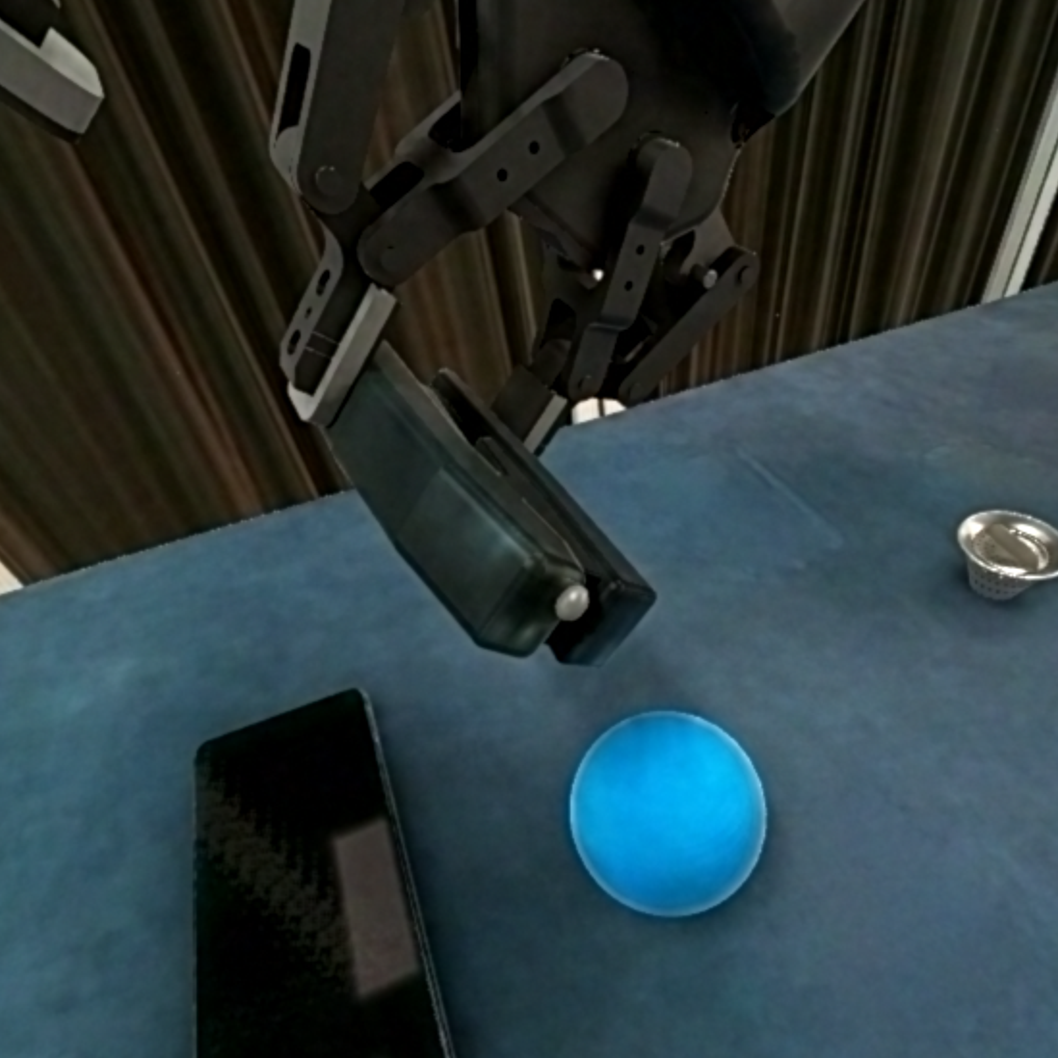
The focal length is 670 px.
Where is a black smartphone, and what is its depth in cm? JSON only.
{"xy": [272, 1051], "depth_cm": 19.9}
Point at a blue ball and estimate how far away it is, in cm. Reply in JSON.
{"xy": [671, 845], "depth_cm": 18.8}
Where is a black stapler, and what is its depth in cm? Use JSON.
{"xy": [552, 582], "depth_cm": 13.0}
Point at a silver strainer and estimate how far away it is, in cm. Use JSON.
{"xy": [1005, 540], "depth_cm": 30.5}
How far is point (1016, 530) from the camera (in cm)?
31.4
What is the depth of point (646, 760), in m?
0.198
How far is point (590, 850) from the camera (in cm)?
20.1
